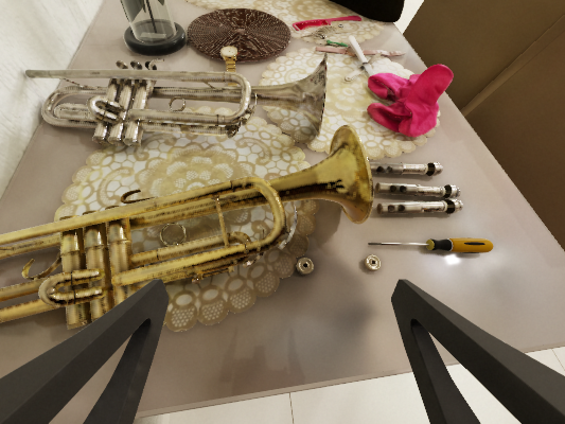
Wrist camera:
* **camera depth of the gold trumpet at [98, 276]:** 23 centimetres
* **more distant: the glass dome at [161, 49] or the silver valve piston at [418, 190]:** the glass dome
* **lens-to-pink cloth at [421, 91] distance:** 41 centimetres
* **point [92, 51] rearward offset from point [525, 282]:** 17 centimetres
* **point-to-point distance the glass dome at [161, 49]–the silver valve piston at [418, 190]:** 57 centimetres
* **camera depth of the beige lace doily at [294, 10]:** 65 centimetres
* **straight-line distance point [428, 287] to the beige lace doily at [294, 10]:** 77 centimetres
